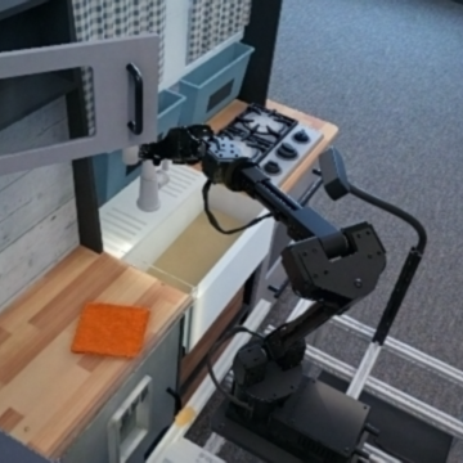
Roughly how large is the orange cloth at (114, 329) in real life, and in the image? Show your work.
Physical size ≈ 11.1 cm
Endpoints: (77, 326), (145, 333)
Apparent size = √((145 - 77)² + (333 - 326)²) = 68 px
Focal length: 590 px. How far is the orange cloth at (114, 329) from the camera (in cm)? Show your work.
Depth = focal length · physical size / apparent size = 590 · 11.1 / 68 = 96.3 cm
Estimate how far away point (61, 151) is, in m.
0.735
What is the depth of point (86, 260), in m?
1.094
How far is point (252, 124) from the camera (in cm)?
147.5
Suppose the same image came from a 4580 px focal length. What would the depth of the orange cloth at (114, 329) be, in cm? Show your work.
Depth = focal length · physical size / apparent size = 4580 · 11.1 / 68 = 747.6 cm
